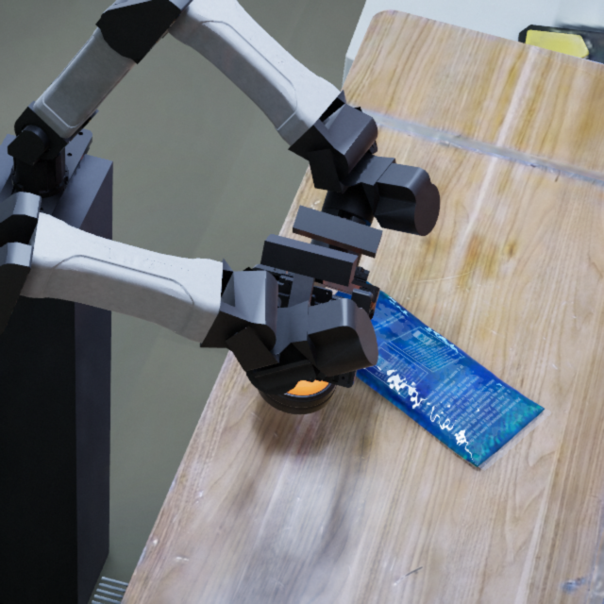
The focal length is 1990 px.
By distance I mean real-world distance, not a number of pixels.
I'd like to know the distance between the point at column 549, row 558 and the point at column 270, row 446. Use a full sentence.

A string stretched from the point at column 549, row 558 to the point at column 270, row 446 would measure 33 centimeters.

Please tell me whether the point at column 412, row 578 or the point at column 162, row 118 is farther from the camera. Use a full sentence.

As for the point at column 412, row 578 and the point at column 162, row 118, the farther away is the point at column 162, row 118.

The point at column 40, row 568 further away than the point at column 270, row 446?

Yes

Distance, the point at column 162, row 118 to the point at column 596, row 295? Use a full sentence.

The distance of the point at column 162, row 118 from the point at column 596, row 295 is about 157 centimeters.

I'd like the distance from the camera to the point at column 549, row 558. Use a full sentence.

The camera is separated from the point at column 549, row 558 by 214 centimeters.

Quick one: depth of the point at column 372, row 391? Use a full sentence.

The picture puts the point at column 372, row 391 at a depth of 227 centimeters.

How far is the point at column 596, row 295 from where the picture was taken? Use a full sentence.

The camera sees the point at column 596, row 295 at a depth of 240 centimeters.

